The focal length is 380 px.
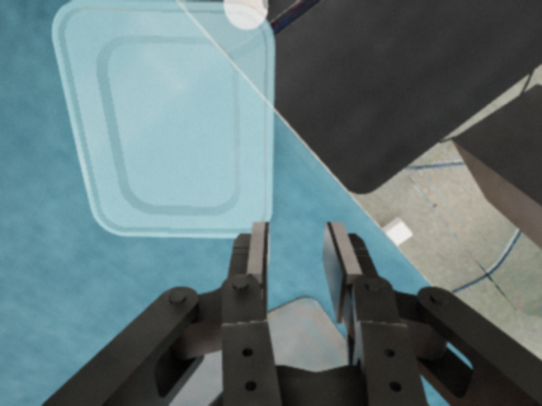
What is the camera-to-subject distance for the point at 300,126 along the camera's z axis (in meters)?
0.80

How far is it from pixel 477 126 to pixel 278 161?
0.48m

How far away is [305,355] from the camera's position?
0.32m

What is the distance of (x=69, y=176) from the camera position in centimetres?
24.5

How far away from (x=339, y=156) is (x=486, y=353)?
0.76 m

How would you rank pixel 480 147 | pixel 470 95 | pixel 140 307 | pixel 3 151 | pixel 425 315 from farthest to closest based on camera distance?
pixel 470 95, pixel 480 147, pixel 140 307, pixel 3 151, pixel 425 315

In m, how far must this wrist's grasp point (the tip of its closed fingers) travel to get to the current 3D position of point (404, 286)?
0.16

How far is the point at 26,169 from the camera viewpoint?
0.797 ft

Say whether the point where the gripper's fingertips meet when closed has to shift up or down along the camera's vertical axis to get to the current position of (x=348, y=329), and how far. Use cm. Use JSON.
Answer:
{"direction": "down", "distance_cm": 2.3}

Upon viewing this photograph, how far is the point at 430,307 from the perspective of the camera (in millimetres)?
110

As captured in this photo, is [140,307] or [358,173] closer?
[140,307]

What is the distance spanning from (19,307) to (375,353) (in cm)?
30.5

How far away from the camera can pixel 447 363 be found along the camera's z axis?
11.7 cm

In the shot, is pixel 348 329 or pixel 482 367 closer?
pixel 482 367

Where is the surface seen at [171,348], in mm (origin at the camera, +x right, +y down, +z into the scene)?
(-30, 44, 116)

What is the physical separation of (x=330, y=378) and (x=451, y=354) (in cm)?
5.1

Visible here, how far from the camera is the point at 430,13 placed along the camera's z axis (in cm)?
70.6

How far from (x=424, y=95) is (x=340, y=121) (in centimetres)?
17.4

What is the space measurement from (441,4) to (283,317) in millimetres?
676

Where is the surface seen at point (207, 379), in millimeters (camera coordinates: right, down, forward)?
(-55, 154, 332)

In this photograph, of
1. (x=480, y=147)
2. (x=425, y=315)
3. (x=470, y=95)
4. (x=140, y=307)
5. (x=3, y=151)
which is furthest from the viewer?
(x=470, y=95)

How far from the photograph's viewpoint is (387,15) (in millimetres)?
707

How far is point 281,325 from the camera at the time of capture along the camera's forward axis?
0.30m

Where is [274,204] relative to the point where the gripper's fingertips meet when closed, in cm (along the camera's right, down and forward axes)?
(-0.8, -1.8, 9.8)

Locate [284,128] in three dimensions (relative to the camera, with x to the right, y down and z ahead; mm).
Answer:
(9, -45, 232)

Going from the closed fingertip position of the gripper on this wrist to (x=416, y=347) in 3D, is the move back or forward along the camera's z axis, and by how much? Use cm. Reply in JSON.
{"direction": "back", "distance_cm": 4.1}

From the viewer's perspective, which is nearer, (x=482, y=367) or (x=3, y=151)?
(x=482, y=367)
